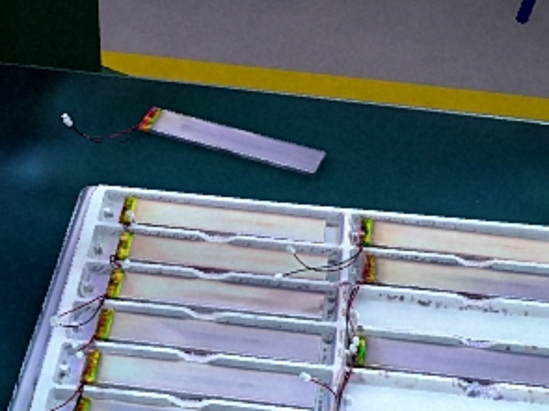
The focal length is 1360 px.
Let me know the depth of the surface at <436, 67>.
2.30 m
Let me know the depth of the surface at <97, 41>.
1.29 m
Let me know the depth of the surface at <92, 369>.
0.73 m
